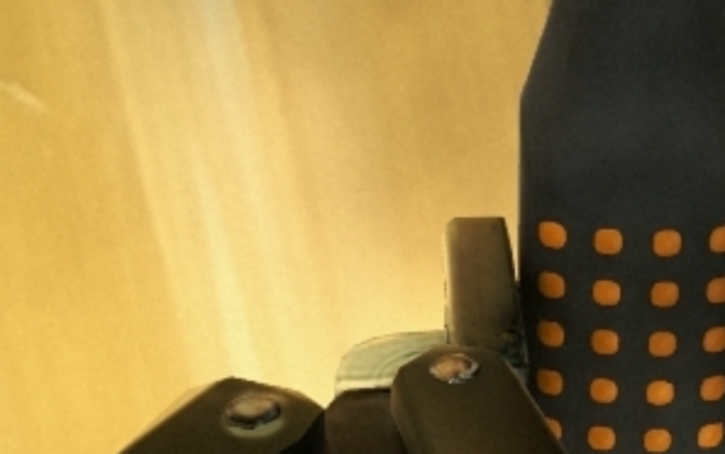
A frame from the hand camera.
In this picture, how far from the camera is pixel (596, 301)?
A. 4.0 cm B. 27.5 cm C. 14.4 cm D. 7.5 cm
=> C
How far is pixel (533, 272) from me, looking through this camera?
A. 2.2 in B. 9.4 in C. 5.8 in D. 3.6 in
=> C
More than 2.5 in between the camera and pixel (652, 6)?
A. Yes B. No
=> A
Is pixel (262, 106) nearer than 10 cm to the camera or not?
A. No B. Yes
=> A
